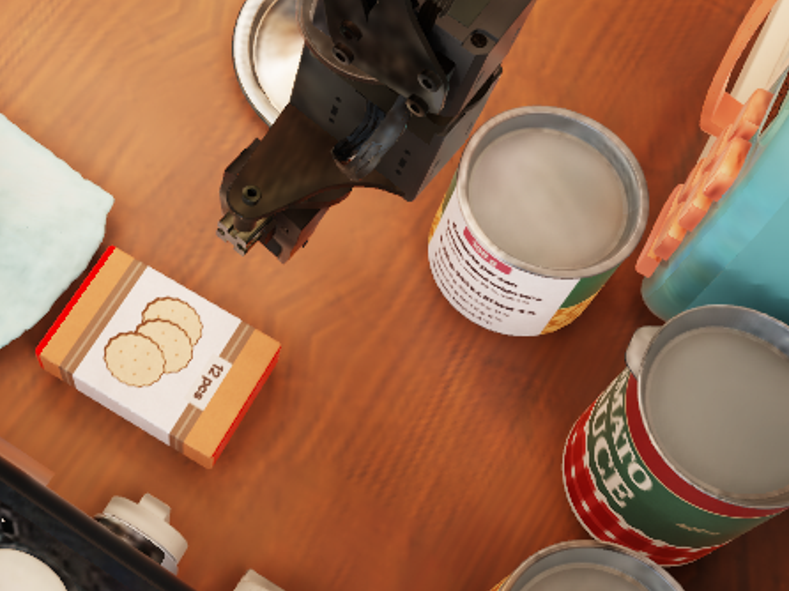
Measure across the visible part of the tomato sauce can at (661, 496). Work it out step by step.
Actual size ≈ 6.0 cm
Endpoints: (576, 423), (720, 546)
Size in the image = √((720 - 576)² + (546 - 423)²) = 189 px
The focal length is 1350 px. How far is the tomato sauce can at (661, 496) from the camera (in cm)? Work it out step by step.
Depth = focal length × actual size / size in the image = 1350 × 6.0 / 189 = 42.9 cm
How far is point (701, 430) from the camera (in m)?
0.402
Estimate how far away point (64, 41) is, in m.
0.539
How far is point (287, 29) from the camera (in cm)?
54.4
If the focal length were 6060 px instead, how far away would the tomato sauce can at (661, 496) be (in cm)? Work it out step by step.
Depth = focal length × actual size / size in the image = 6060 × 6.0 / 189 = 192.4 cm
